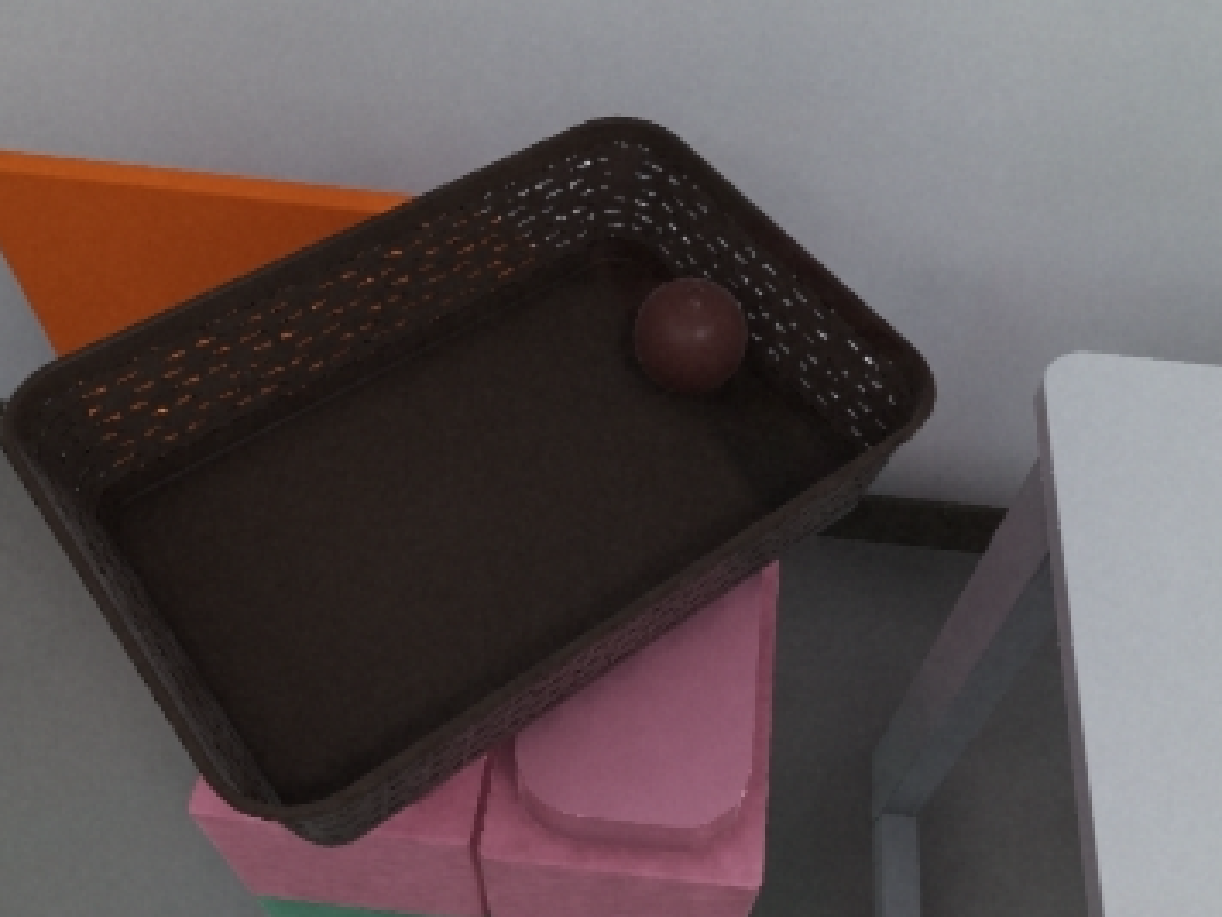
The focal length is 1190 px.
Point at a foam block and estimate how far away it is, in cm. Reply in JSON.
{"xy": [671, 784], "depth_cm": 63.6}
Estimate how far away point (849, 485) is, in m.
0.67
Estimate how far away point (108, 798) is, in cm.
113.3
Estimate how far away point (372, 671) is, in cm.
65.7
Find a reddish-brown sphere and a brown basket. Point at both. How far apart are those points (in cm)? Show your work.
Reddish-brown sphere: at (695, 341), depth ≈ 72.5 cm
Brown basket: at (417, 613), depth ≈ 67.8 cm
Offset in the image plane ≈ 22.7 cm
Depth offset = 72.5 − 67.8 = 4.7 cm
Total distance = √(offset in the image plane² + depth offset²) = √(22.7² + 4.7²) = 23.2 cm
